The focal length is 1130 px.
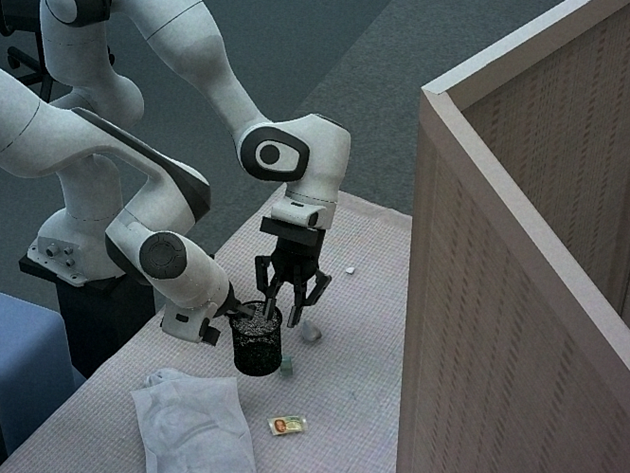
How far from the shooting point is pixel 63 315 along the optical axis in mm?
2343

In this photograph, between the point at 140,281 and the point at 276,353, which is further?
the point at 276,353

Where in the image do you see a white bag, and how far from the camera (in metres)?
(210,439), 1.878 metres

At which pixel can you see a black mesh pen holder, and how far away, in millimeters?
(260,359), 1899 millimeters

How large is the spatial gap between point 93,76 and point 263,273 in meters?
0.467

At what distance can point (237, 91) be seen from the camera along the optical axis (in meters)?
1.899

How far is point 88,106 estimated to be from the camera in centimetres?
204.0

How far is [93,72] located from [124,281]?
19.04 inches

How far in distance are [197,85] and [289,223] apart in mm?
285

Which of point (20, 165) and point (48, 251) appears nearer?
point (20, 165)

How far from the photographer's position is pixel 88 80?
197.4 cm

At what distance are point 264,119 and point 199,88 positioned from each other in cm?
12.4

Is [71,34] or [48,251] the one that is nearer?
[71,34]

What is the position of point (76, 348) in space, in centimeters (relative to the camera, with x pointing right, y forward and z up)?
(-50.7, 239.1, -23.7)

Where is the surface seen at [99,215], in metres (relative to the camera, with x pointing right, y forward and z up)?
(-0.415, 2.160, 0.040)

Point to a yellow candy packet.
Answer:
(280, 425)

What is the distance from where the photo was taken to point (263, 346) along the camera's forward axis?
1.882m

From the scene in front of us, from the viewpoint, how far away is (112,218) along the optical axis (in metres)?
2.182

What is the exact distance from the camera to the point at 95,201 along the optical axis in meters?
2.137

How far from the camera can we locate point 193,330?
1.715 m
